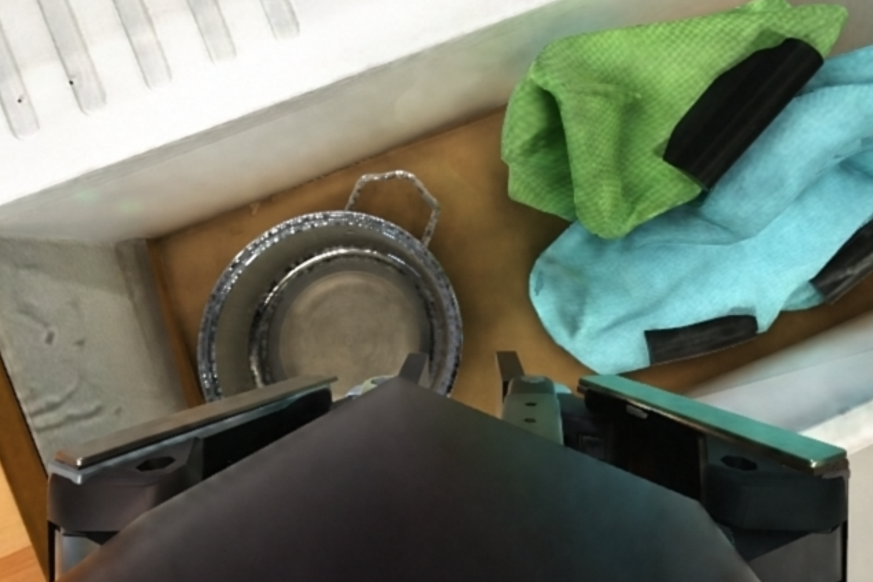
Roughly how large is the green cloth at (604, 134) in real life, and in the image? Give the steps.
True size ≈ 8.8 cm
Edges: (501, 156), (795, 95)
Apparent size = √((795 - 501)² + (156 - 95)²) = 300 px
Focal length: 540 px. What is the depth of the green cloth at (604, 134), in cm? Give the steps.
Depth = focal length × true size / apparent size = 540 × 8.8 / 300 = 15.8 cm
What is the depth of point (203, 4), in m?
0.149
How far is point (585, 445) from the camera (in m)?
0.130
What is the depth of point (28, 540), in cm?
13.8
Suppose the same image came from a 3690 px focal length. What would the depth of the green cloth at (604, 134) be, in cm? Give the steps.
Depth = focal length × true size / apparent size = 3690 × 8.8 / 300 = 108.2 cm
